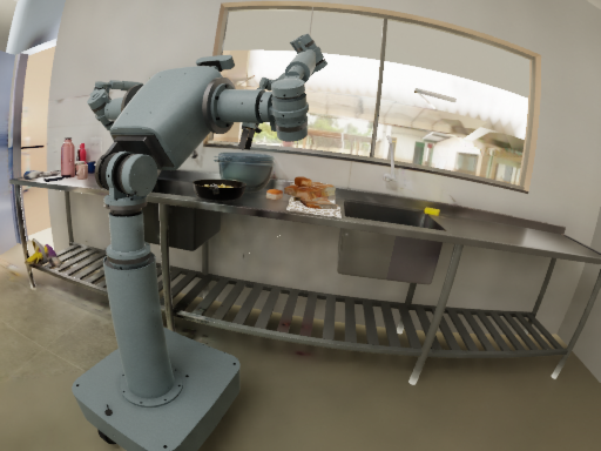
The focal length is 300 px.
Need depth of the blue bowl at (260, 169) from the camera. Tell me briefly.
1.58 m or so.
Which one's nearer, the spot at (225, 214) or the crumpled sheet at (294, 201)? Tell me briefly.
The crumpled sheet at (294, 201) is nearer.
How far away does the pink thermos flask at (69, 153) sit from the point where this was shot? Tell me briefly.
1.64 m from the camera.
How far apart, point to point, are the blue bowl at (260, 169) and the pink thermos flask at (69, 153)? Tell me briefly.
1.41 m or so.
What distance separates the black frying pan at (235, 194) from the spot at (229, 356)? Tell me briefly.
It comes to 0.73 m.
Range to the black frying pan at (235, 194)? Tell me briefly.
Maybe 1.39 m.
